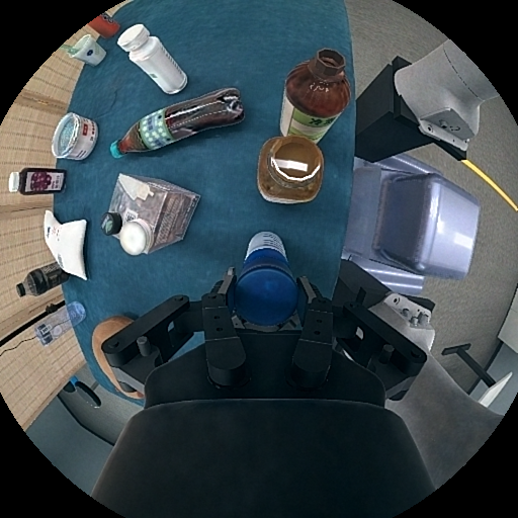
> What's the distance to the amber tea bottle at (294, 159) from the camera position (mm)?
About 140 mm
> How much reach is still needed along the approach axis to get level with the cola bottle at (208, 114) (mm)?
About 129 mm
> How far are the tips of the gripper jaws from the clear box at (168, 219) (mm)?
About 166 mm
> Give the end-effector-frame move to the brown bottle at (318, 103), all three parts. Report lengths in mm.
Right by 46 mm / up by 160 mm / forward by 28 mm
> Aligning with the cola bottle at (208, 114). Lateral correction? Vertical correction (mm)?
Left by 79 mm / up by 198 mm
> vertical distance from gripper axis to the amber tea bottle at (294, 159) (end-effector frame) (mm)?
Up by 100 mm
